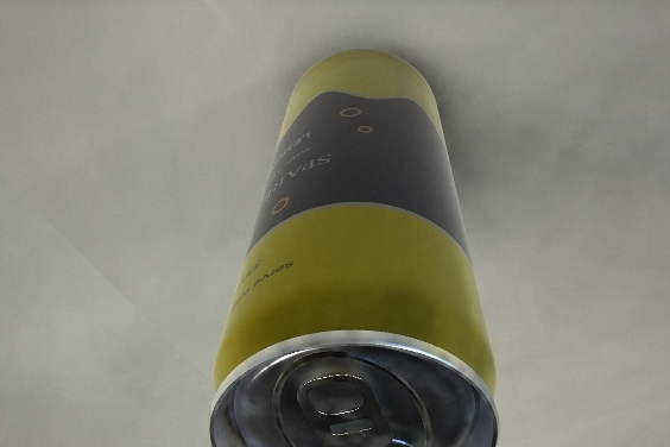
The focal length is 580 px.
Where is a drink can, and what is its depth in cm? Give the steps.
Position in the image: (370, 201)
Opposite edges: (237, 282), (477, 282)
Span in the image = 477 - 237 = 240 px
True span: about 4.8 cm
Distance from the camera = focal length * true span / span in the image = 580 * 4.8 / 240 = 11.6 cm
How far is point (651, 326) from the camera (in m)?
0.289
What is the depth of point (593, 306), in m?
0.280
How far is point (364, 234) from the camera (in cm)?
10.9
